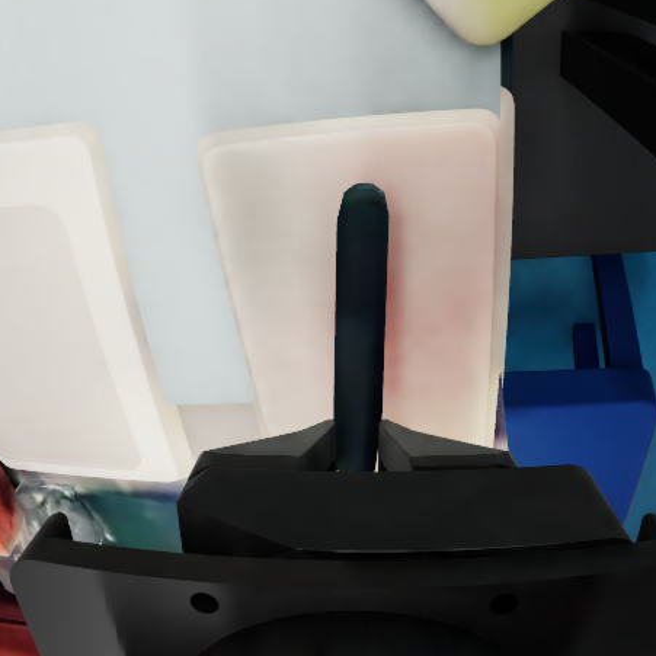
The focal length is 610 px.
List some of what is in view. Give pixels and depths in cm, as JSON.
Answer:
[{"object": "black tweezers", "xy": [362, 399], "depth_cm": 16.4}, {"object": "white rectangular slab", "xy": [28, 304], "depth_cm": 17.8}]

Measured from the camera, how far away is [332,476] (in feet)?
0.323

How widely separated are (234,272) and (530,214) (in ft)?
1.913

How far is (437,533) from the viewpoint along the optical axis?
8.6 centimetres

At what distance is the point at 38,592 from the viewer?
7.8 cm

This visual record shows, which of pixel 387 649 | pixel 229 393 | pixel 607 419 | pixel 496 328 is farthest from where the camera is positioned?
pixel 607 419

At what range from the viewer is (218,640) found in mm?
78

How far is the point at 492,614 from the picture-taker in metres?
0.074

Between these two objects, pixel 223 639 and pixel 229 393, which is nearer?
pixel 223 639

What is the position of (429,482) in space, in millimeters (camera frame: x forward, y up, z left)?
(97, -25, -16)

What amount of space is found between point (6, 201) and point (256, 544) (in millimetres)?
131

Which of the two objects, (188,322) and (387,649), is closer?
(387,649)

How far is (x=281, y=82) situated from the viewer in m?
0.144

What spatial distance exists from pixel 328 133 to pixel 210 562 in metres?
0.108

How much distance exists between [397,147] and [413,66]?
2.1 cm

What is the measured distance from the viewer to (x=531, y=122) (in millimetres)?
612

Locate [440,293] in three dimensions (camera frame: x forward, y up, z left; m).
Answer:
(0.175, 0.010, -0.033)

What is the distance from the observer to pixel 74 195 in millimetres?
160
